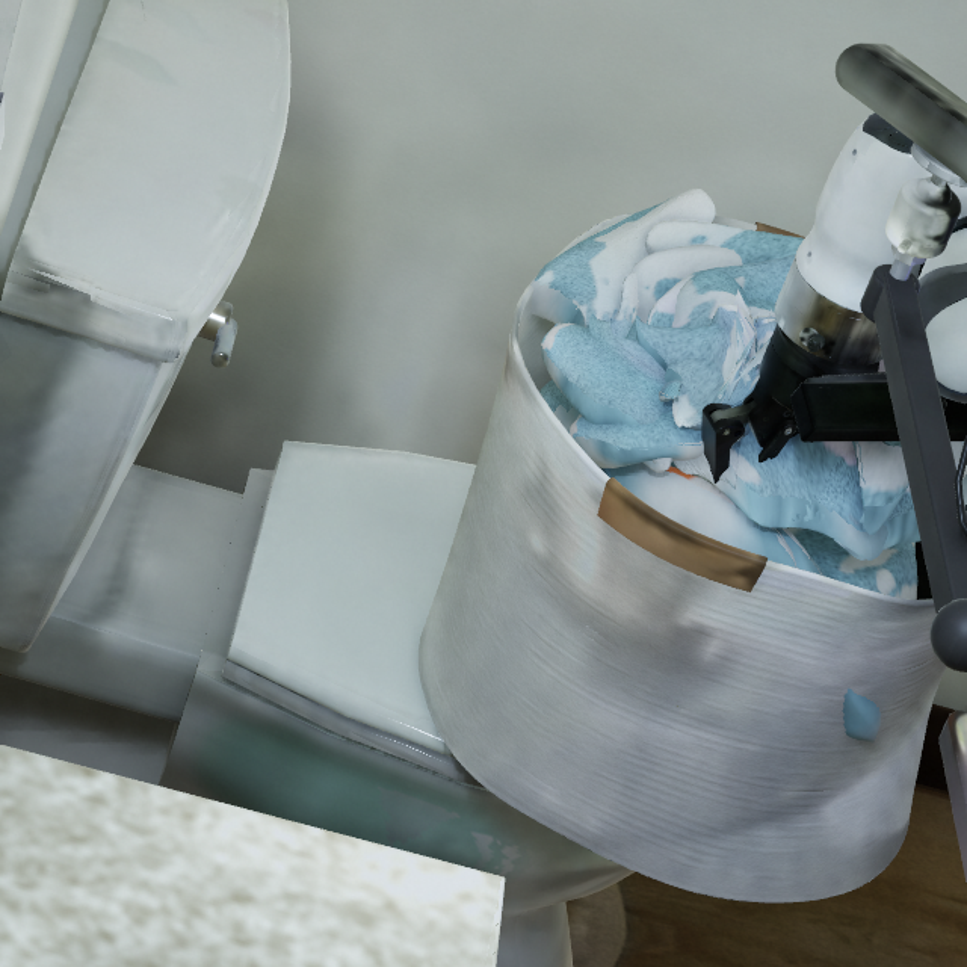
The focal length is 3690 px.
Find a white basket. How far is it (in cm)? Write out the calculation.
Position in the image: (716, 745)
Edge pixels: (465, 501), (901, 845)
Size in pixels = sqrt((901 - 465)**2 + (845 - 501)**2) = 555 px
True size ~ 45.1 cm
Depth = focal length * true size / size in pixels = 3690 * 45.1 / 555 = 299.9 cm
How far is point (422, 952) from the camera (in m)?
2.135
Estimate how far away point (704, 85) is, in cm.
325.8
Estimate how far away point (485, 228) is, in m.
3.365
